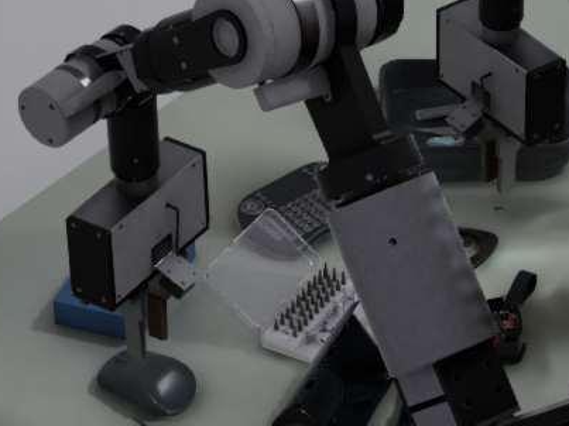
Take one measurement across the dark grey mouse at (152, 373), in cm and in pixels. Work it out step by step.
Real size ≈ 5.5 cm
Edges: (135, 405), (163, 354)
Apparent size = √((163 - 135)² + (405 - 354)²) = 58 px
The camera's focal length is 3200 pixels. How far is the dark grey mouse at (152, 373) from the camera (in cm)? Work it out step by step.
Depth = focal length · real size / apparent size = 3200 · 5.5 / 58 = 303.4 cm
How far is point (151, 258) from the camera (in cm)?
272.8
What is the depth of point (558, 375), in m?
2.914
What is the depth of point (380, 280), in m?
2.281
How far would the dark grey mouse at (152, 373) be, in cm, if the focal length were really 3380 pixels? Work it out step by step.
Depth = focal length · real size / apparent size = 3380 · 5.5 / 58 = 320.5 cm
